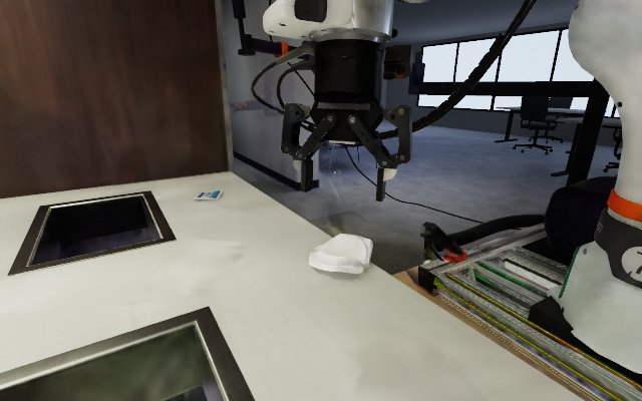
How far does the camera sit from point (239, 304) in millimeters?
342
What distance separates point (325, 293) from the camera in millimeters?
361
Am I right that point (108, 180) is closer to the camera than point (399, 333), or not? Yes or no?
no
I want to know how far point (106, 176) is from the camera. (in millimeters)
736
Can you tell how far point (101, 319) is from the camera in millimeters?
318
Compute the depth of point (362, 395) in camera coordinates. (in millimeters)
241
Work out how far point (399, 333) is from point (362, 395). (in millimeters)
77
